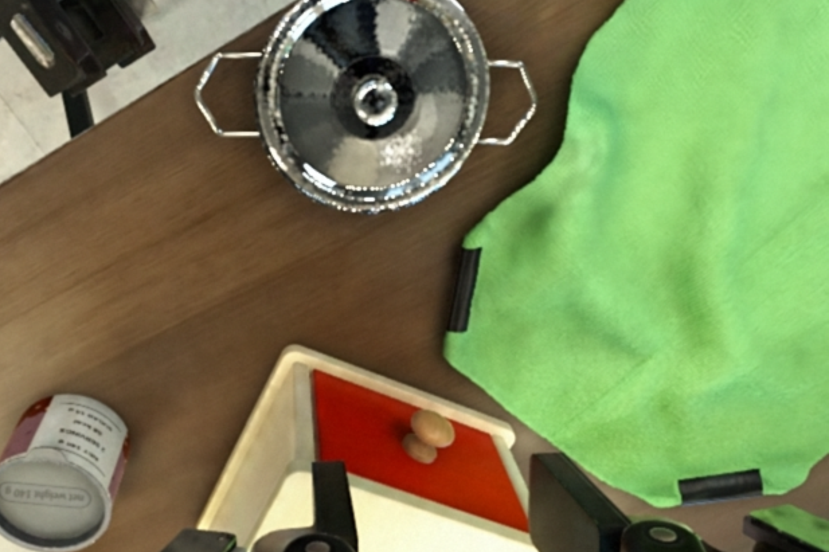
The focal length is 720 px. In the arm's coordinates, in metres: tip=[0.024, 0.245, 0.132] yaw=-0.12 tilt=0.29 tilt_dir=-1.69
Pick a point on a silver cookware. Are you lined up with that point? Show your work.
Silver cookware: at (344, 121)
Spot straight below the gripper: (354, 199)
Error right in the image ≈ -0.008 m
Error up in the image ≈ 0.046 m
Image right, in the arm's axes = (cos(yaw), sin(yaw)) = (cos(-0.12), sin(-0.12)) = (0.993, -0.120)
Image up, in the arm's axes = (-sin(yaw), cos(yaw)) = (0.120, 0.993)
Move = error right × image right + error up × image up = -0.008 × (0.993, -0.120) + 0.046 × (0.120, 0.993) = (-0.002, 0.047) m
Goal = tip + move = (0.024, 0.245) + (-0.002, 0.047) = (0.022, 0.292) m
Distance to move = √((-0.002)² + 0.047²) = 0.047 m
Lined up (within 0.02 m)? 0.047 ≥ 0.02, so no
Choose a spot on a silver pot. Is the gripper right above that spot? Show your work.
Silver pot: at (264, 141)
Spot straight below the gripper: (354, 199)
Error right in the image ≈ -0.043 m
Error up in the image ≈ 0.038 m
Image right, in the arm's axes = (cos(yaw), sin(yaw)) = (cos(-0.12), sin(-0.12)) = (0.993, -0.120)
Image up, in the arm's axes = (-sin(yaw), cos(yaw)) = (0.120, 0.993)
Move = error right × image right + error up × image up = -0.043 × (0.993, -0.120) + 0.038 × (0.120, 0.993) = (-0.038, 0.043) m
Goal = tip + move = (0.024, 0.245) + (-0.038, 0.043) = (-0.014, 0.288) m
Distance to move = √((-0.038)² + 0.043²) = 0.057 m
Lined up (within 0.02 m)? 0.057 ≥ 0.02, so no
